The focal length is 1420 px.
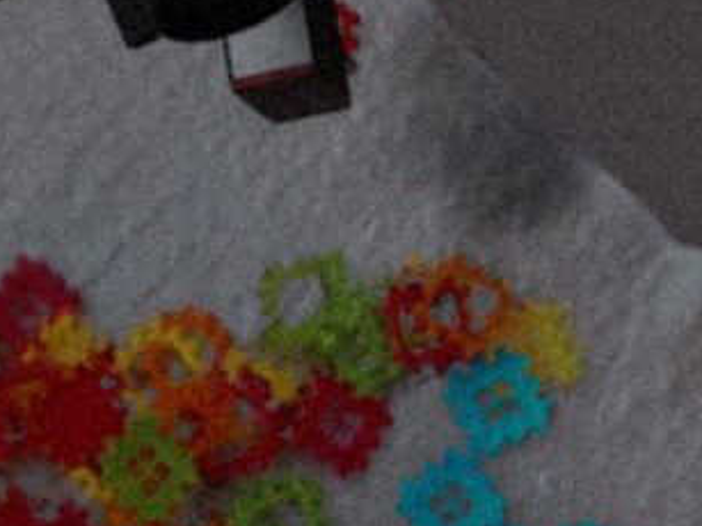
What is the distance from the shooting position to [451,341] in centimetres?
84.3

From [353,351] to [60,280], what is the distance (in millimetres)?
189

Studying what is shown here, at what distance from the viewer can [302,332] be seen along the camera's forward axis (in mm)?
854

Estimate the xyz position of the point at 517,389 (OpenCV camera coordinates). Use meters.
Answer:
(0.097, 0.074, 0.827)

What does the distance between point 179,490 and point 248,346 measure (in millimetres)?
92

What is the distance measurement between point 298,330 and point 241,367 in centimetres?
4.0

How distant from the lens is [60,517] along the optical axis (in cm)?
85.4

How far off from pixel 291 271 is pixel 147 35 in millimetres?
363

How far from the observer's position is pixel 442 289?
84.4 cm

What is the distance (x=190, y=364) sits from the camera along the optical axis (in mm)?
863

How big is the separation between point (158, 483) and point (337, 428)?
0.108m

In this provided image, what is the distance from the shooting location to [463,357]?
2.738ft

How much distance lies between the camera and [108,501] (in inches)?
33.74

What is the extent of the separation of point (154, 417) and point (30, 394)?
0.247 ft

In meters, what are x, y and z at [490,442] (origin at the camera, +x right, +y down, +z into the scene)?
(0.081, 0.104, 0.827)

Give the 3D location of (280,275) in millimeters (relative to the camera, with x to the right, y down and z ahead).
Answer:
(-43, 7, 868)

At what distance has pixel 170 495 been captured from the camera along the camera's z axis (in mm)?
845

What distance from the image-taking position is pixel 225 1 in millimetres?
515
